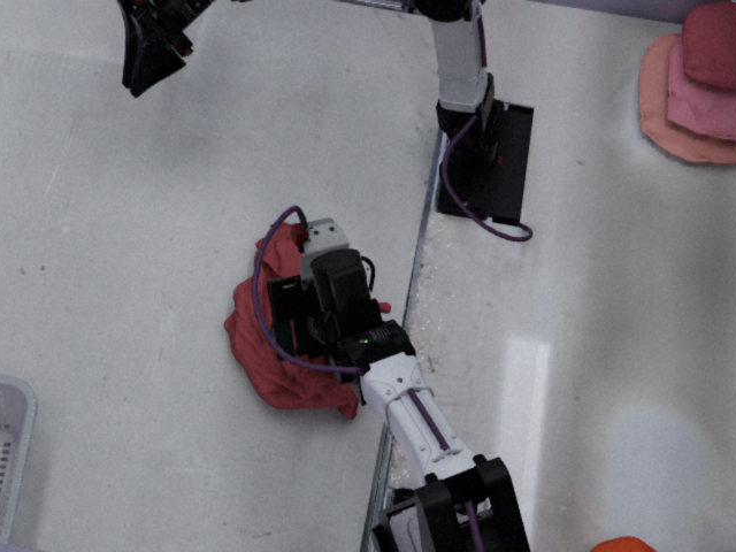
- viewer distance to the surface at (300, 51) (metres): 2.09
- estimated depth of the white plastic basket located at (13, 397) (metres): 1.73
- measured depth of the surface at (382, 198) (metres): 1.98
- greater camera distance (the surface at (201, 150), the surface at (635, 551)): surface at (201, 150)
